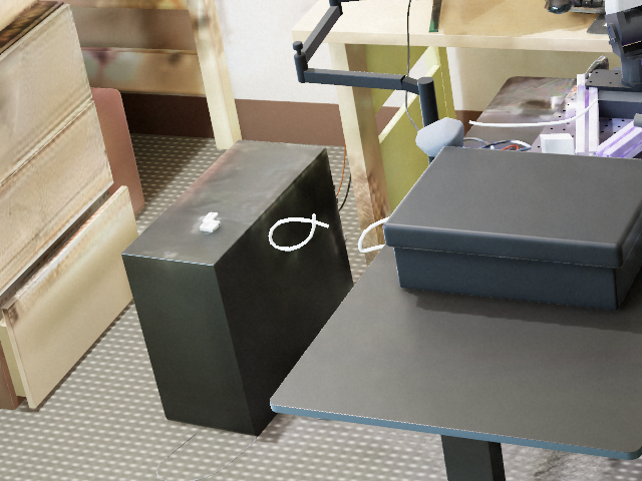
Q: what's the real distance pixel [305, 152] to the black box near [489, 192]
Options: 121 cm | 57 cm
A: 121 cm
Q: what's the real distance pixel [502, 386] to pixel [36, 362]
Options: 816 cm | 175 cm | 378 cm
A: 175 cm
Q: what's the real distance pixel [58, 84] to pixel [571, 220]
Options: 344 cm | 178 cm
A: 178 cm
Q: what's the real distance pixel [601, 256] to pixel [433, 255]
Options: 51 cm | 30 cm
A: 30 cm
Q: Compared to the black box near [489, 192], how much farther from the lens is pixel [305, 152]?
Options: 116 cm | 192 cm
A: 116 cm
